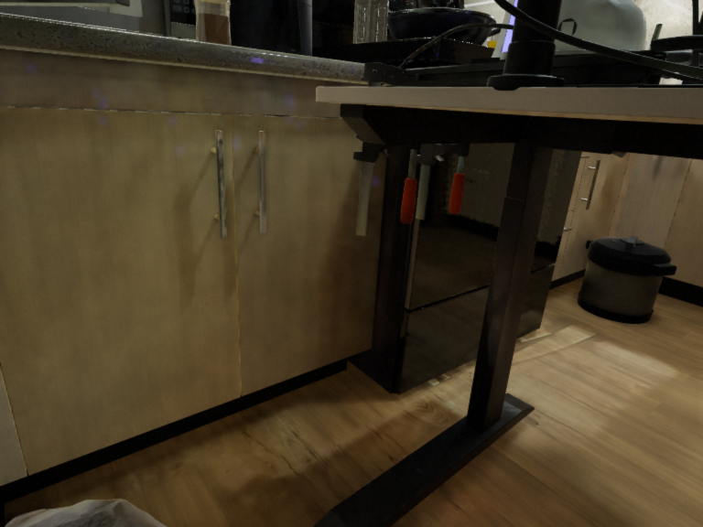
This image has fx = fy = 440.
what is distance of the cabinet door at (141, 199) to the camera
77.0 cm.

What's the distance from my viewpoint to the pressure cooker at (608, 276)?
177.6 cm.

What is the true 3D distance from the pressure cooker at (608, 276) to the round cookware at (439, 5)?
128.2 cm.

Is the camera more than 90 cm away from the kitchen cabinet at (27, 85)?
No.

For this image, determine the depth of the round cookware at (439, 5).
108.2 cm.

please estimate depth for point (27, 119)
64.1 cm.

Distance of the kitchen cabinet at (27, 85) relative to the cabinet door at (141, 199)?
22.3 cm.

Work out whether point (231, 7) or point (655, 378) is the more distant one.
Point (655, 378).

